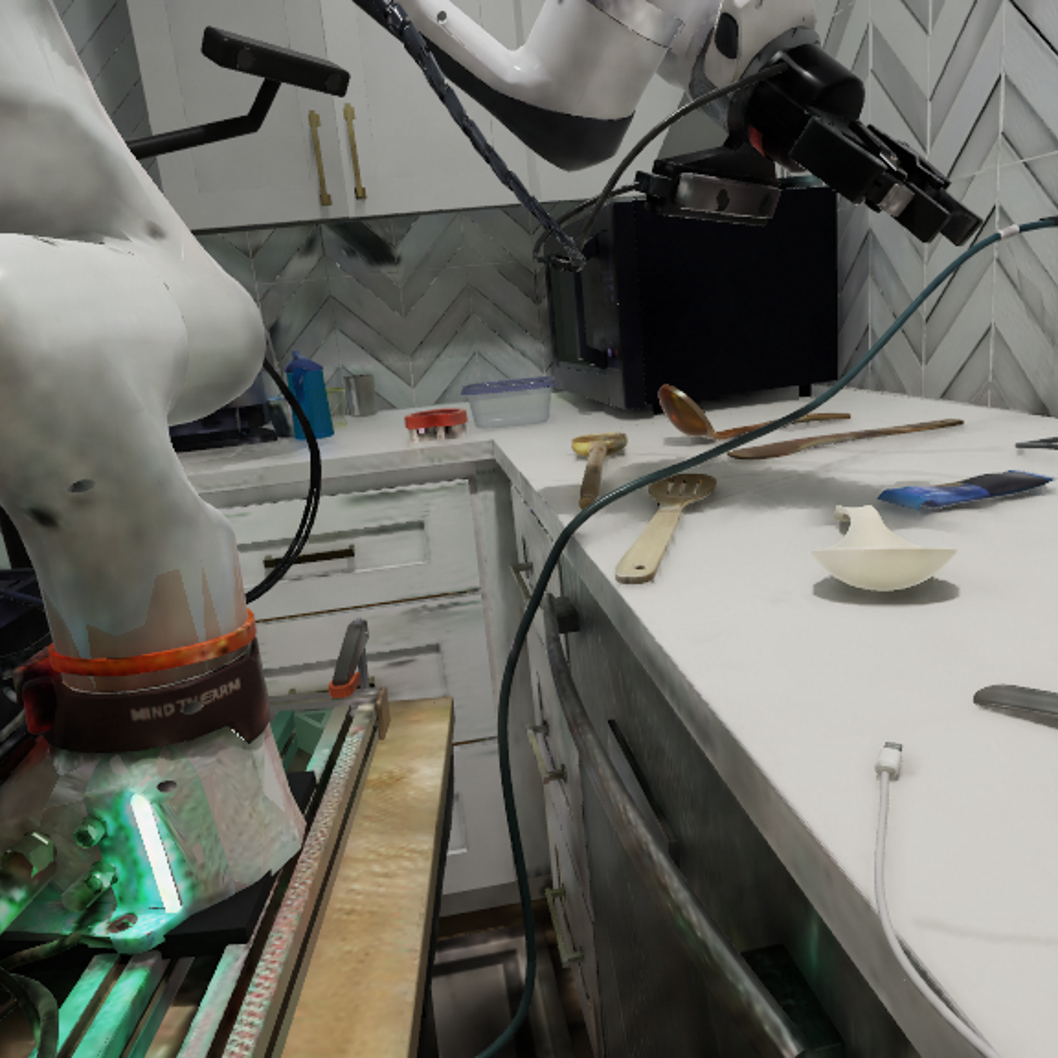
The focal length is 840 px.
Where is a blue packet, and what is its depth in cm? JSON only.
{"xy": [930, 495], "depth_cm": 65.3}
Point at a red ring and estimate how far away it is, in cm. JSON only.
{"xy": [441, 421], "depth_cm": 131.8}
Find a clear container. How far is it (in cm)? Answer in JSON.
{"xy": [485, 408], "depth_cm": 138.9}
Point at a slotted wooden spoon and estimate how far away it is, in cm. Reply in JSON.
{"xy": [640, 553], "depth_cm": 59.4}
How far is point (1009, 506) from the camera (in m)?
0.651
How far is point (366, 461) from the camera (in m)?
1.268
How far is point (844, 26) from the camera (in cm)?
133.8
